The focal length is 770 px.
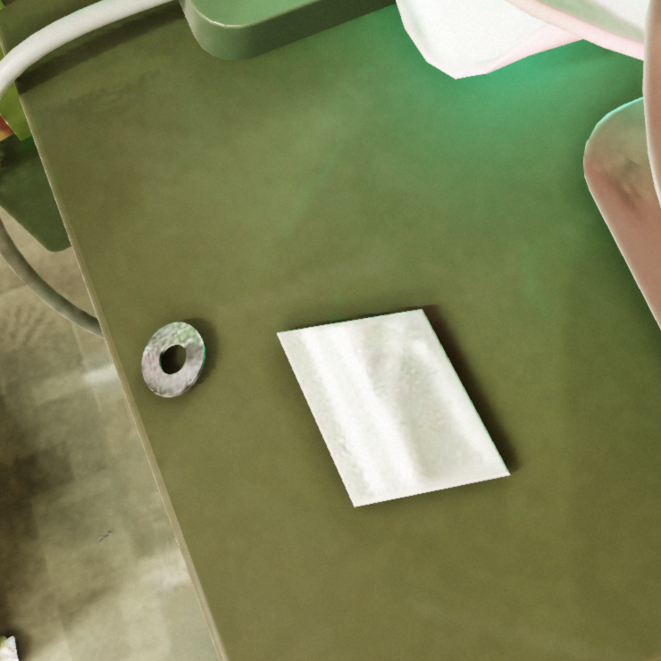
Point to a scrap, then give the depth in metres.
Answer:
[0,647], 0.852 metres

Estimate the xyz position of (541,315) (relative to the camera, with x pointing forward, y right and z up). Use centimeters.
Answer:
(15.8, 4.3, 0.3)

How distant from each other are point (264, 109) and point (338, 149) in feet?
0.065

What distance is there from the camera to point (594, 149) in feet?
0.495

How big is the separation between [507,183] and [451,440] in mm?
59

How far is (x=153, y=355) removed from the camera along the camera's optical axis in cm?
15.7

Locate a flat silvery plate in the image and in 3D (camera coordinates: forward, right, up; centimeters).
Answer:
(393, 414), at (15.0, 1.2, -1.6)

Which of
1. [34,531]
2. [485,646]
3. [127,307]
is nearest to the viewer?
[485,646]

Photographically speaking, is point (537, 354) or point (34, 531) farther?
point (34, 531)

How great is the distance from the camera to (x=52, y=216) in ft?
0.830

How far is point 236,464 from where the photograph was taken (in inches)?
5.96

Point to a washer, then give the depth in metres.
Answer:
(179, 334), 0.158 metres

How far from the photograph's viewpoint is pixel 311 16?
0.576 ft

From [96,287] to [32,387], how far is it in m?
0.864

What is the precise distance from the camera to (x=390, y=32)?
182 millimetres

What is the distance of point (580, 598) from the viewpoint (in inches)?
5.53

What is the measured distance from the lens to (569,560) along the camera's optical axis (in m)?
0.143

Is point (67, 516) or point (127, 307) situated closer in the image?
point (127, 307)

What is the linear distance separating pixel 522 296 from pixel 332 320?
0.040 m

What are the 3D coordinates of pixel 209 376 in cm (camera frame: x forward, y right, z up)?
(15.7, -2.5, -0.9)
